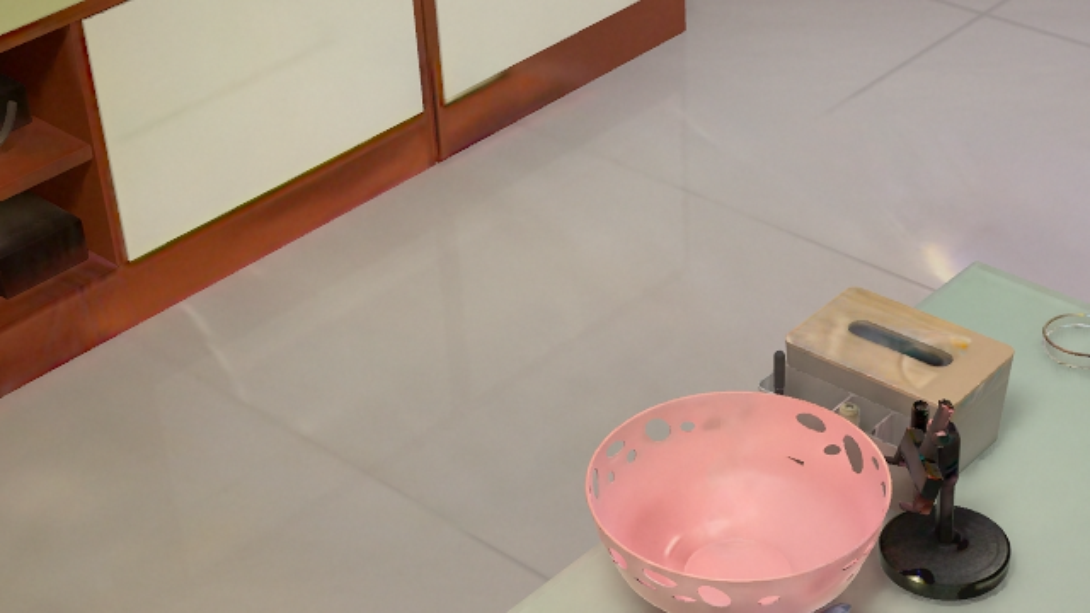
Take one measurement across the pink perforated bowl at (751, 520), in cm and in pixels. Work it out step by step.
Real span ≈ 26.0 cm
Edge pixels: (588, 502), (890, 502)
Apparent span = 890 − 588 = 302 px
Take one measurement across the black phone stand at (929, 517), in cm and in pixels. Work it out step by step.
Real span ≈ 14.4 cm
Edge pixels: (899, 443), (964, 599)
Apparent span = √((964 − 899)² + (599 − 443)²) = 169 px
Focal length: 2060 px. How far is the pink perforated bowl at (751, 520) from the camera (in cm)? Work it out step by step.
Depth = focal length × real span / apparent span = 2060 × 26.0 / 302 = 177.4 cm
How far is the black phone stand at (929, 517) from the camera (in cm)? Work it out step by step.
Depth = focal length × real span / apparent span = 2060 × 14.4 / 169 = 175.5 cm
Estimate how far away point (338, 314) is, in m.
2.94
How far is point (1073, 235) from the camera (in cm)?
300.8
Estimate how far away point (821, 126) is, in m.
3.33
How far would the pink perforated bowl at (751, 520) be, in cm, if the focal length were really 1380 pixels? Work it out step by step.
Depth = focal length × real span / apparent span = 1380 × 26.0 / 302 = 118.8 cm
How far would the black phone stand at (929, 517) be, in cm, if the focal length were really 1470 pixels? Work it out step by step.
Depth = focal length × real span / apparent span = 1470 × 14.4 / 169 = 125.3 cm
